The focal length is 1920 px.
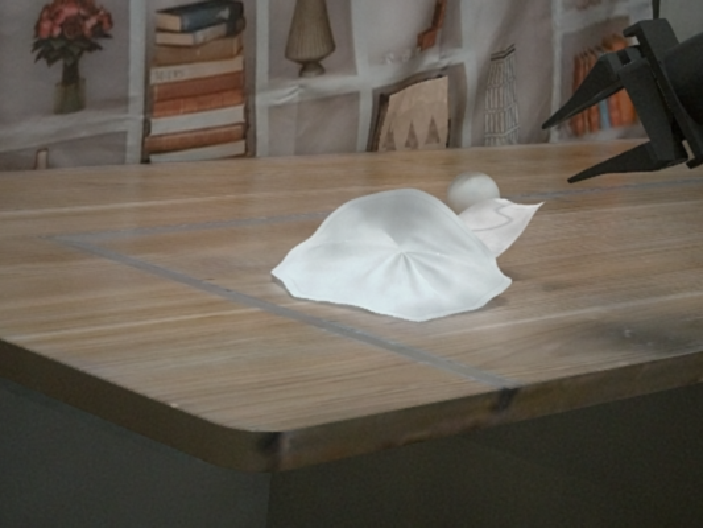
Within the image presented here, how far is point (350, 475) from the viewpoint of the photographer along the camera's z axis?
306.0 cm

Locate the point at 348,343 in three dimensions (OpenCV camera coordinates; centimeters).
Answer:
(-0.2, 5.2, 124.6)

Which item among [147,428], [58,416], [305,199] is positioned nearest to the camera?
[147,428]

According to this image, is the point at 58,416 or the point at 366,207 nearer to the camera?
the point at 366,207

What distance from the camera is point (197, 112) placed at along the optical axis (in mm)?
1939

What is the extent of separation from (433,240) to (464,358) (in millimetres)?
278

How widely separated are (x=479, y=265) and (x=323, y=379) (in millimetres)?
323

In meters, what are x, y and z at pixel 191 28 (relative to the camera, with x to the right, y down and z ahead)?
(-0.158, -0.234, 1.909)

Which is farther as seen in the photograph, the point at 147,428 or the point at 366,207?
the point at 366,207

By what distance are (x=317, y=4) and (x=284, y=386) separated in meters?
0.982

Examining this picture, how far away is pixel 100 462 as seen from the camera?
2.913 m

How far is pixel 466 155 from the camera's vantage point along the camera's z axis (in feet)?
7.166

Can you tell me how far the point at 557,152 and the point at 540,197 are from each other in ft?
1.192

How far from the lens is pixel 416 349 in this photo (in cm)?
124.8

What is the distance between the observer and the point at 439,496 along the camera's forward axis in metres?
2.929

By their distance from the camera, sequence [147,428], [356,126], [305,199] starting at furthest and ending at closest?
[356,126]
[305,199]
[147,428]

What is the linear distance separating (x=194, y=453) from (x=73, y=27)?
0.826 meters

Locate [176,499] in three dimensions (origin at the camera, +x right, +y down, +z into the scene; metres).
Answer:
(-0.278, 0.373, 3.042)

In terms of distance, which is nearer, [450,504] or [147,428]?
[147,428]

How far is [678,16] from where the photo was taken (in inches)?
101.52

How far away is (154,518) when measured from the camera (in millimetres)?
3017

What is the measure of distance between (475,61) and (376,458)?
942 mm

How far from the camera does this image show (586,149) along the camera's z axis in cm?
232.9
